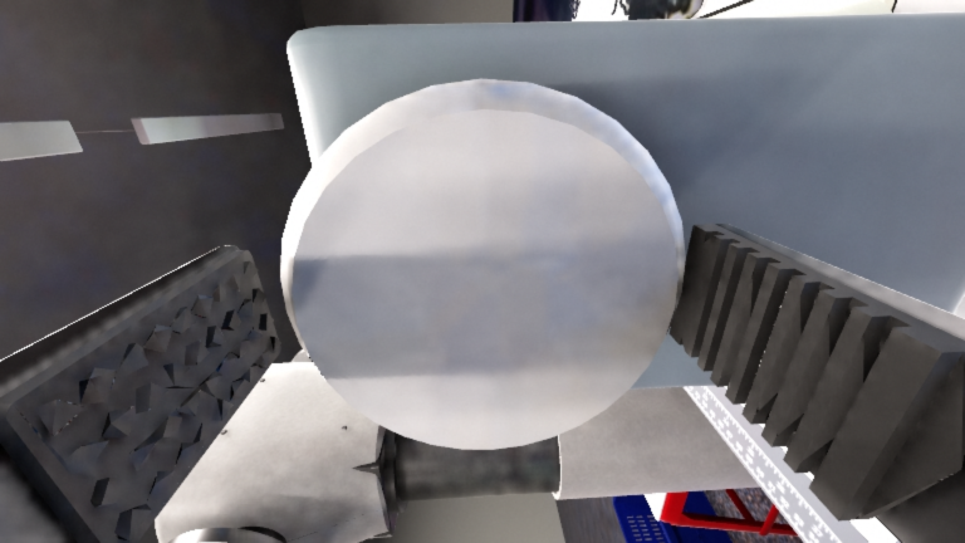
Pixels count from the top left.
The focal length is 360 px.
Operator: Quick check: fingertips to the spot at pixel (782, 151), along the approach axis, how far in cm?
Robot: 3.2 centimeters
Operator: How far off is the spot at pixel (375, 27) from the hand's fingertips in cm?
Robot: 6.3 centimeters
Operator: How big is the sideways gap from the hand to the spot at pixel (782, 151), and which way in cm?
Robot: 8.0 centimeters to the right
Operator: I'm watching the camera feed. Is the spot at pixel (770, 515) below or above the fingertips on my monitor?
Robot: below
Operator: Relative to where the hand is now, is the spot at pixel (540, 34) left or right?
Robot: right
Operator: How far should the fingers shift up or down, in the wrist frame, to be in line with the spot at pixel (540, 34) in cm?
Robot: 4.8 centimeters up
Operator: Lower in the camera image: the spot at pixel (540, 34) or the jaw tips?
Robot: the jaw tips
